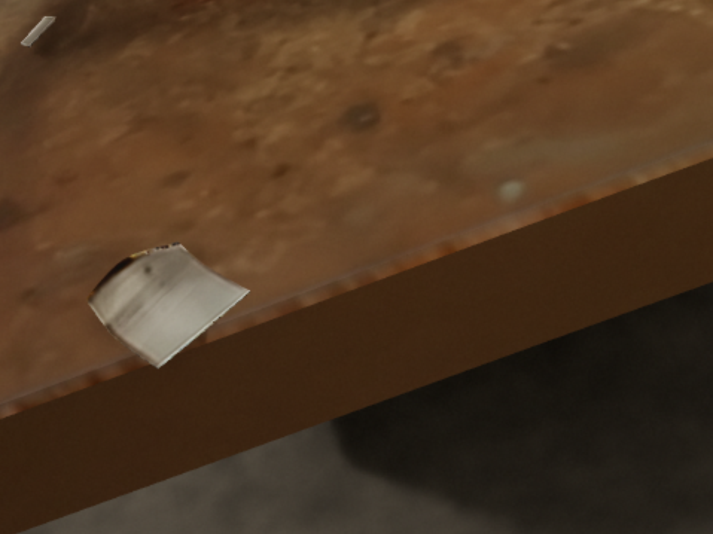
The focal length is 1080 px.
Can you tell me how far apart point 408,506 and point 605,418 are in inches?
8.49

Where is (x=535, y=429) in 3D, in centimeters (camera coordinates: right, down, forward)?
(18.1, 16.5, 109.6)

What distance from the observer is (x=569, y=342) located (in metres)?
1.155

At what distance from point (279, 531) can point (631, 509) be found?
0.350m

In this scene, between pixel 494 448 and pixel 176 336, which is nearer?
pixel 176 336

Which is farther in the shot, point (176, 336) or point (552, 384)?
point (552, 384)

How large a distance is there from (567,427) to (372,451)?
20.3 cm

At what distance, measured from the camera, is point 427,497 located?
3.534 ft

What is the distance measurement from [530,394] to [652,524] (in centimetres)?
19.0

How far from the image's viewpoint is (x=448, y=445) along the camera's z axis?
3.644ft

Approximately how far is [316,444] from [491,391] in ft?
0.640

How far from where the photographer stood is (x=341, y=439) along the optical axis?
1151 mm

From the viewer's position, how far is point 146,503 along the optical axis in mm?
1164

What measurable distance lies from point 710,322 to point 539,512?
279 mm

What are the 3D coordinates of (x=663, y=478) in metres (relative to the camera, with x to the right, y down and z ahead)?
(0.291, 0.201, 1.023)

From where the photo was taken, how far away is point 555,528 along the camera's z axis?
1018 millimetres

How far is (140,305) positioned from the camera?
228 millimetres

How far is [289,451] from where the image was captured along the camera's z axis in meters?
1.159

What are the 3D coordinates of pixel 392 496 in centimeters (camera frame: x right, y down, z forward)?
(3.6, 23.1, 108.9)

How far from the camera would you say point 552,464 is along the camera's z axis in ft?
3.490
